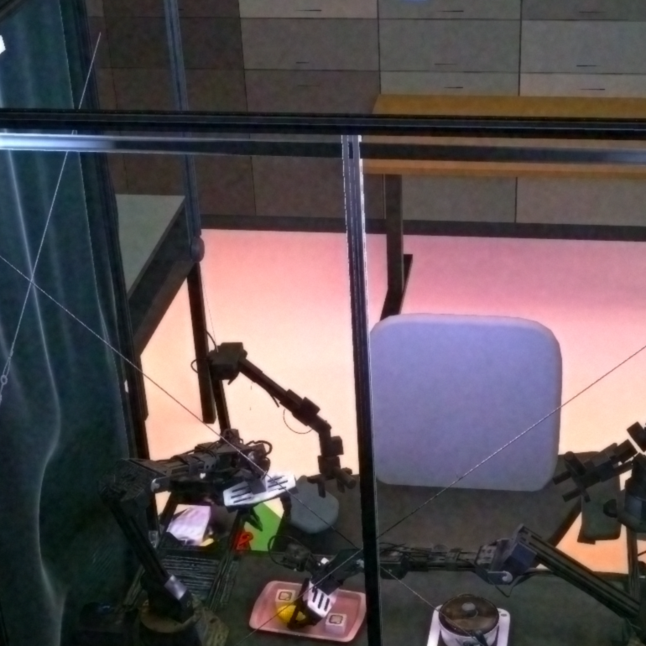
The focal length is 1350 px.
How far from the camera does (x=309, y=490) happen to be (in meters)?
3.394

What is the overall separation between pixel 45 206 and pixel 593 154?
1099mm

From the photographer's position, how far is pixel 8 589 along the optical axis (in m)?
2.177

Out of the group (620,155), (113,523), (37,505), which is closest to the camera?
(620,155)

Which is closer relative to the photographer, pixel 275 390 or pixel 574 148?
pixel 574 148

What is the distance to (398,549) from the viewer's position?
8.316 feet

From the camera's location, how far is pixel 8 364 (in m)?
2.104

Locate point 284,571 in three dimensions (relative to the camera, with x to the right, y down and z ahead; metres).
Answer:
(-0.082, 0.531, 2.862)

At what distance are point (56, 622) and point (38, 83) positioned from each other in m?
0.960

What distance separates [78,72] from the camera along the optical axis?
8.228ft

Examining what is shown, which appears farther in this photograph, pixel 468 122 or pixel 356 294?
pixel 356 294

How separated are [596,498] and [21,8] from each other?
5.809ft

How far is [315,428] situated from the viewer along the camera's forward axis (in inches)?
115.92

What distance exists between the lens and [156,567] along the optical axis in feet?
8.216

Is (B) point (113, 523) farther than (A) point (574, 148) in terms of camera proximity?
Yes

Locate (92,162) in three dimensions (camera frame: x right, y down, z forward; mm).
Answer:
(-440, -306, 2593)

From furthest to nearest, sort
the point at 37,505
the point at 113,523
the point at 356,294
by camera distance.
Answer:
the point at 113,523 → the point at 37,505 → the point at 356,294

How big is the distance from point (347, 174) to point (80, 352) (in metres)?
1.033

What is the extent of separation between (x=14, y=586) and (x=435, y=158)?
107.5 centimetres

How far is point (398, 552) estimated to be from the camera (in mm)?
2548

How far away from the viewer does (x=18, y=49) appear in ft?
7.167

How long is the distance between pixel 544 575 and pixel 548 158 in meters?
1.449

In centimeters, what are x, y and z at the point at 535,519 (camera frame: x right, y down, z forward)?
(53.0, 49.0, 332.9)
